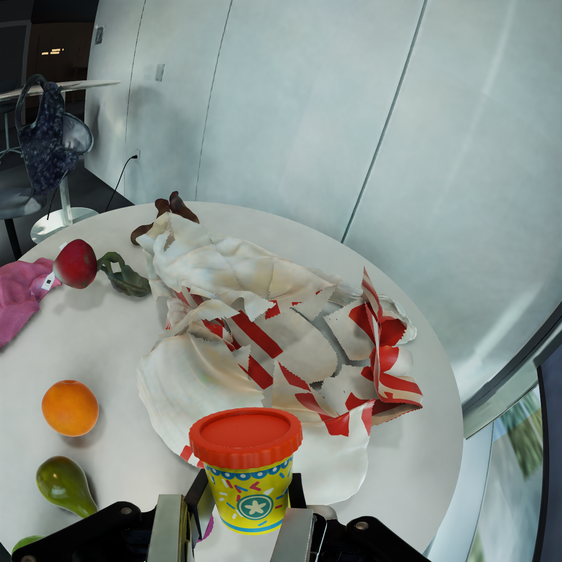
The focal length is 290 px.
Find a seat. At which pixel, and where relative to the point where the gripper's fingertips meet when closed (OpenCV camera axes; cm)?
(28, 199), offset (-105.2, -45.1, 74.5)

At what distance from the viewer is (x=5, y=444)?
0.216 meters

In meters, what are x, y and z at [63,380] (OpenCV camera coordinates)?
(-0.273, 0.125, 0.279)

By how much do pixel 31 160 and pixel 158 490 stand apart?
4.352ft

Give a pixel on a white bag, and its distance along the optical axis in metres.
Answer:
(223, 362), 0.332 metres

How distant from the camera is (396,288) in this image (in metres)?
0.734

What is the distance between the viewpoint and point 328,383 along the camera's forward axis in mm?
395

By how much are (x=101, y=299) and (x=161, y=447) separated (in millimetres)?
296

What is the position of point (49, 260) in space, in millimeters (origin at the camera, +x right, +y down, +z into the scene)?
(-480, -42, 470)

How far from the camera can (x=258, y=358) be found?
0.454m

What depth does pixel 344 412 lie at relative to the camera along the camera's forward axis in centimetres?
38.4

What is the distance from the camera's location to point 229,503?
4.00 inches

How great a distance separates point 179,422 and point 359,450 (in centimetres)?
19.6

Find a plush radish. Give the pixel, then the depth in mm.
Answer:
(73,271), 382 mm

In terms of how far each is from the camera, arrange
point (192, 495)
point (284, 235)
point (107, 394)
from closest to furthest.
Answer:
point (192, 495) → point (107, 394) → point (284, 235)

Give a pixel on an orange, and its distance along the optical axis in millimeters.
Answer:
(63,413), 240 millimeters

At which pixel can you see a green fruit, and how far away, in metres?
[70, 488], 0.190 metres

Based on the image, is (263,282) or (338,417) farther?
(263,282)

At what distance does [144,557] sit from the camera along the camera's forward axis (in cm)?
7.0

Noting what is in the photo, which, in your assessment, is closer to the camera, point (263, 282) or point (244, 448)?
point (244, 448)

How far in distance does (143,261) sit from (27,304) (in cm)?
26.6

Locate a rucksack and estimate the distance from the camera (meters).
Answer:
(48, 154), 0.867 meters

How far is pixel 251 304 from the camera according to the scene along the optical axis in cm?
38.4
